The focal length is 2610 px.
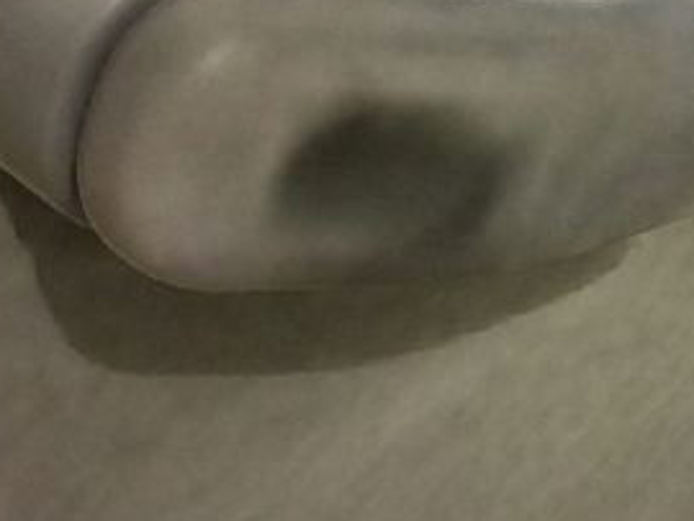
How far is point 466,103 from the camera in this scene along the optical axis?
485 millimetres

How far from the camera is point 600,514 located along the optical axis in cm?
75.7

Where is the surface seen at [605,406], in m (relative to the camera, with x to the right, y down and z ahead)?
(0.072, 0.041, 0.726)

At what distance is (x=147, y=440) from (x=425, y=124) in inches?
5.23

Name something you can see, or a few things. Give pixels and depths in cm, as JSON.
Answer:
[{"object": "white corded gadget", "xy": [564, 139], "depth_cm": 51.2}]

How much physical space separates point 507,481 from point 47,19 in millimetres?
278

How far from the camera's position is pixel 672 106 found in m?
0.542

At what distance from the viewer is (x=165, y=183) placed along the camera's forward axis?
45.7 centimetres

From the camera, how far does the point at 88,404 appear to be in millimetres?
561

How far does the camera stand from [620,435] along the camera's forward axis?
2.430 ft

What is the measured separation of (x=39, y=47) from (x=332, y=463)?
7.86 inches

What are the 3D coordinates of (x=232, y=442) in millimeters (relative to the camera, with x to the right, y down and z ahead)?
(-26, 42, 606)

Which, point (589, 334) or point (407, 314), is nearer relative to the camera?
point (407, 314)

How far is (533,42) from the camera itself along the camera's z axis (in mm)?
497

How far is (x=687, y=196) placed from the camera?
57.7 centimetres

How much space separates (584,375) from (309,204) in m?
0.246
